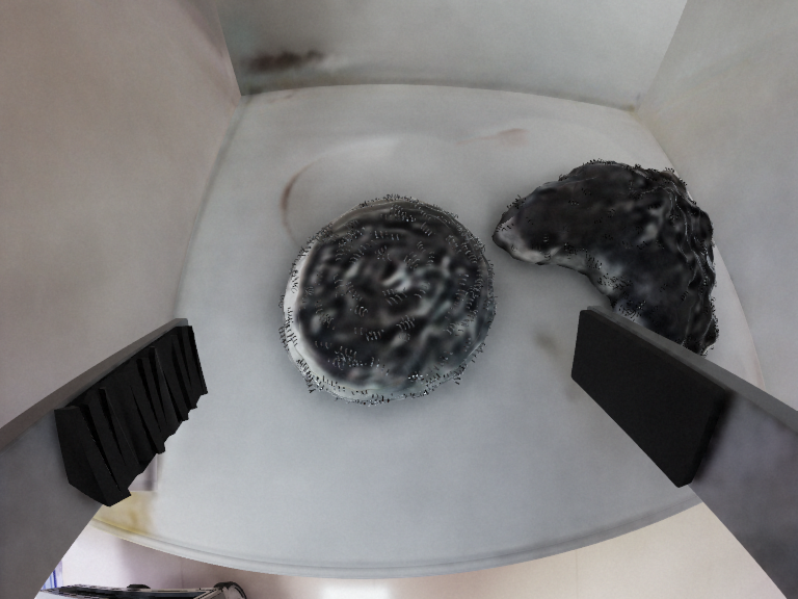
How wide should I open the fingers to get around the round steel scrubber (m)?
0.079m

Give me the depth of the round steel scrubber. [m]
0.118m

